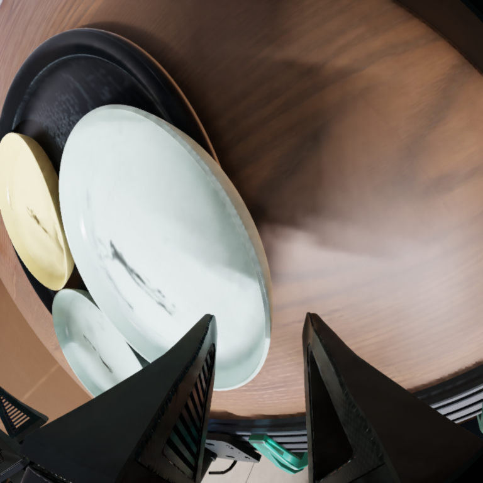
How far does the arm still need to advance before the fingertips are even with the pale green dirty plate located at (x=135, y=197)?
around 53 mm
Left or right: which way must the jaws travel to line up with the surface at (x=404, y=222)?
right
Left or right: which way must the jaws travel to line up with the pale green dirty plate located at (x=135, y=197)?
left
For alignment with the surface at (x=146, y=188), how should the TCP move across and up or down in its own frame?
left: 61 mm, up: 45 mm
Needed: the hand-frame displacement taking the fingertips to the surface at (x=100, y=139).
left: 99 mm, up: 74 mm, forward: 64 mm
